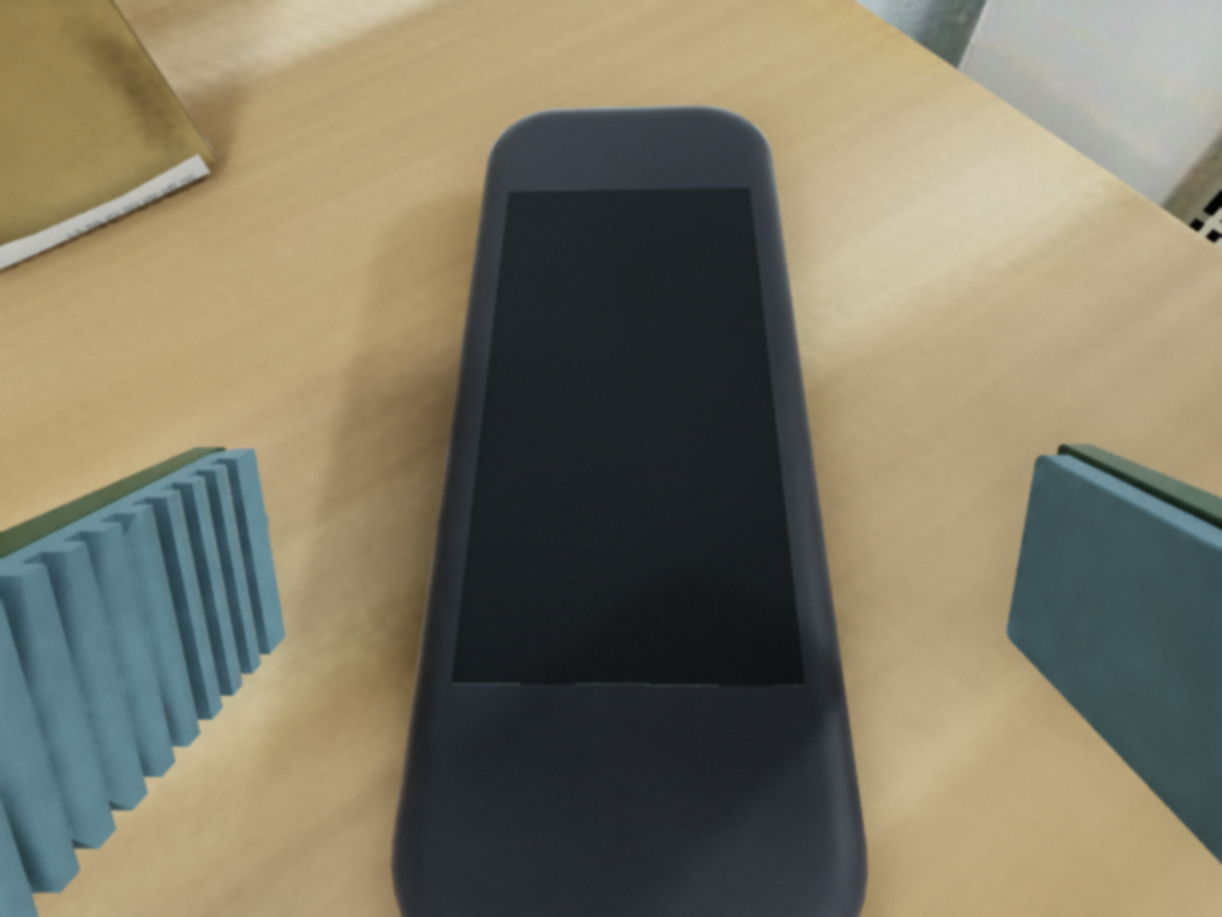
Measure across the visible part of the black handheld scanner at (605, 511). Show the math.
Real span ≈ 5.9 cm
Edge pixels: (437, 511), (820, 511)
Span in pixels = 820 - 437 = 383 px
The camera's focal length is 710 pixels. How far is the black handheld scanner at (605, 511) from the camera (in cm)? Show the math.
Depth = focal length * real span / span in pixels = 710 * 5.9 / 383 = 10.9 cm
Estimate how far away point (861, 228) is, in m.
0.168
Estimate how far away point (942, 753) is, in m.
0.114
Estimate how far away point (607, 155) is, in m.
0.147
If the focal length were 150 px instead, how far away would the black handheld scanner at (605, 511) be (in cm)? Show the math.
Depth = focal length * real span / span in pixels = 150 * 5.9 / 383 = 2.3 cm
